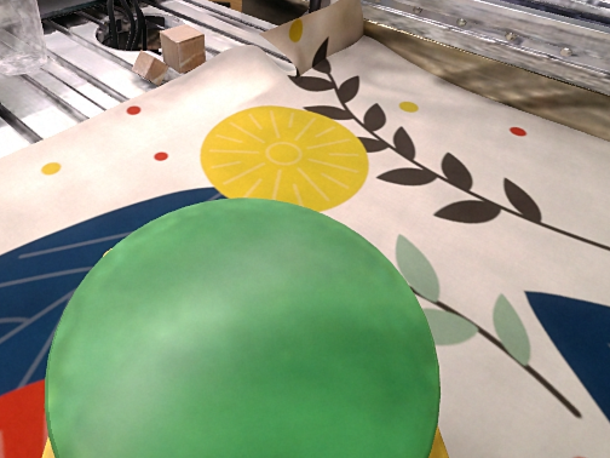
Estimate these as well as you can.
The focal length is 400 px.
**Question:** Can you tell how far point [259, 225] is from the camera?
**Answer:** 7.5 centimeters

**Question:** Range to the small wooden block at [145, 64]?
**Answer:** 32.3 centimeters

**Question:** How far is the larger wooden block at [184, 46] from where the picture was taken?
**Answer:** 33.7 centimeters

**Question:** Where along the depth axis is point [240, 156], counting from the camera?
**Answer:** 28.4 centimeters

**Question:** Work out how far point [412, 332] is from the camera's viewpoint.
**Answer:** 6.6 centimeters

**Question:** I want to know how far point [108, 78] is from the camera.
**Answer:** 33.6 centimeters

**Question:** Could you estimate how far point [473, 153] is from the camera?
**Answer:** 31.7 centimeters

